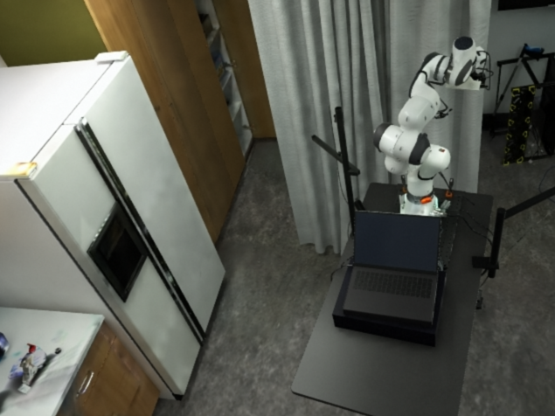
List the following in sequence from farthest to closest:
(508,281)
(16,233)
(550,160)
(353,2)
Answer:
(550,160) → (508,281) → (353,2) → (16,233)

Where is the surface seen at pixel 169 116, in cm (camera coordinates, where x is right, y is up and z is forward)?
(-62.0, 52.2, 290.7)

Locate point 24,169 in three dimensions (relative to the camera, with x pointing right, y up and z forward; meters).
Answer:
(-0.859, 0.132, 1.729)

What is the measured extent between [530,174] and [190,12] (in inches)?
99.73

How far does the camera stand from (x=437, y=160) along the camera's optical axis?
2.09 meters

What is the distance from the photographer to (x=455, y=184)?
9.721 ft

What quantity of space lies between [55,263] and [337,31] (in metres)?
1.59

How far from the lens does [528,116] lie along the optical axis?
3.37 meters

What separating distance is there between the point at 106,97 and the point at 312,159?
1.24m

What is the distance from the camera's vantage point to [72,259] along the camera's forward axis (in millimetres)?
2036

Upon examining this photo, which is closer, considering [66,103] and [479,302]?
[66,103]

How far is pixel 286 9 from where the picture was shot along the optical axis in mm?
2320

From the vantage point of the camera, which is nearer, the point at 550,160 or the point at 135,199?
the point at 135,199

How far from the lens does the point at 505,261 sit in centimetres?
309.3

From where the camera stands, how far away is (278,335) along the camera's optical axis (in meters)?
3.06

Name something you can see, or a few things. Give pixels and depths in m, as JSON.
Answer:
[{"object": "wooden cabinet door", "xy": [192, 118], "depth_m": 3.193}, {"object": "wooden kitchen cabinet", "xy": [106, 335], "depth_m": 2.351}, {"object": "black box", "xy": [408, 333], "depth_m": 1.939}, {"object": "laptop", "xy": [401, 283], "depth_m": 2.021}]

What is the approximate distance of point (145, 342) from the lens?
243.2cm

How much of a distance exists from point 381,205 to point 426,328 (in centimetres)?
78.2
